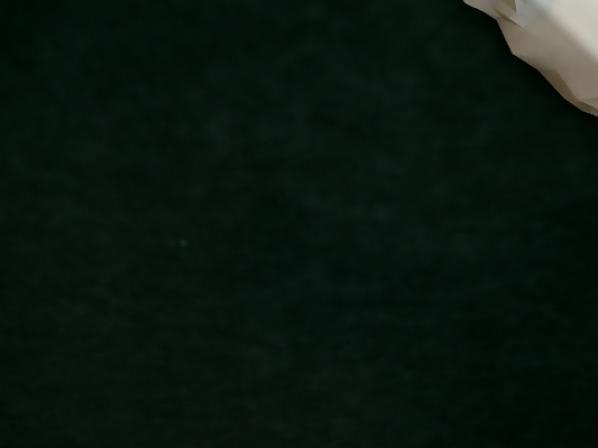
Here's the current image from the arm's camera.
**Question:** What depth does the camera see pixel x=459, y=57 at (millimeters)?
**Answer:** About 201 millimeters.

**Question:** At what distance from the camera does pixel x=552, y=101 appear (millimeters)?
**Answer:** Estimated at 208 millimeters.

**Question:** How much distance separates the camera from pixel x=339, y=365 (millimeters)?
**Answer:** Maybe 262 millimeters.

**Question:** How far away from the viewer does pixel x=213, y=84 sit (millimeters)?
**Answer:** Pixel x=213, y=84 sits about 206 millimeters away.

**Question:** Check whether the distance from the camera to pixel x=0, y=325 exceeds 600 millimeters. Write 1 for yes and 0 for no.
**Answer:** 0

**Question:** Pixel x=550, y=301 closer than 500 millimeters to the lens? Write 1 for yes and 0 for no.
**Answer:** 1

